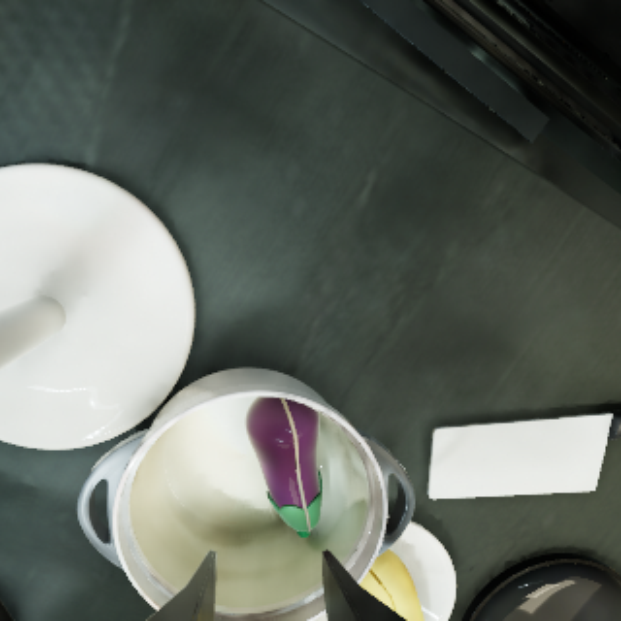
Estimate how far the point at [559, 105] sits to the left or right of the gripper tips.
146 mm right
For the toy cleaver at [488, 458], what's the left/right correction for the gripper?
126 mm right
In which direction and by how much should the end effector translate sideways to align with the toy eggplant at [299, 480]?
16 mm right
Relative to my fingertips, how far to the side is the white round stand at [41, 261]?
103 mm left
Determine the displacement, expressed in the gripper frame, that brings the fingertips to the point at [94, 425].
85 mm left, then 44 mm up, then 55 mm forward
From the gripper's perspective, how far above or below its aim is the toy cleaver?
22 mm up
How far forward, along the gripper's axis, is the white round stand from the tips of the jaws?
27 mm
